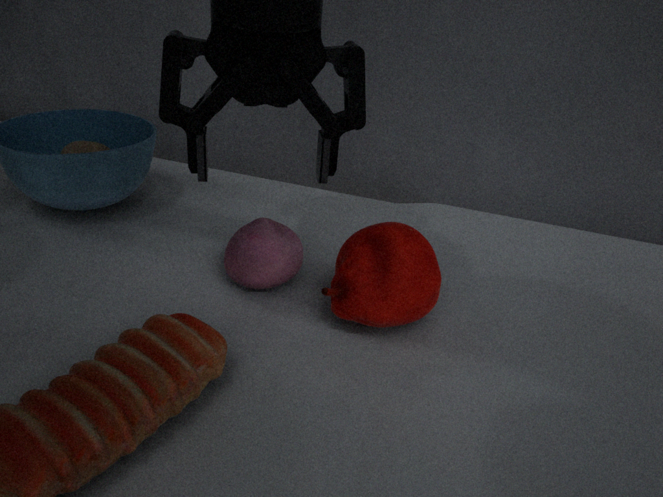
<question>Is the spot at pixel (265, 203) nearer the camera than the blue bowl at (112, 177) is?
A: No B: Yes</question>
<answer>A: No</answer>
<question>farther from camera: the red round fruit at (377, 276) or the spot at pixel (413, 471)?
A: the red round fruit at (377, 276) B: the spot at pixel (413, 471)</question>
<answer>A: the red round fruit at (377, 276)</answer>
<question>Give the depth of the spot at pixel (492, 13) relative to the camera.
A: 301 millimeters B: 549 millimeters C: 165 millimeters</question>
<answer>B: 549 millimeters</answer>
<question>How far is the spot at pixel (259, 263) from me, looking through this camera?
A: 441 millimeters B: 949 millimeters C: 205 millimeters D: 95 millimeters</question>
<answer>A: 441 millimeters</answer>
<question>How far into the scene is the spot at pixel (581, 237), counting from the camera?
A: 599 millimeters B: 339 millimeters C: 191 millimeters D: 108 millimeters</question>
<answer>A: 599 millimeters</answer>
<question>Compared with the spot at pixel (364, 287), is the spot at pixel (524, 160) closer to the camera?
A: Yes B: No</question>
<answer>B: No</answer>
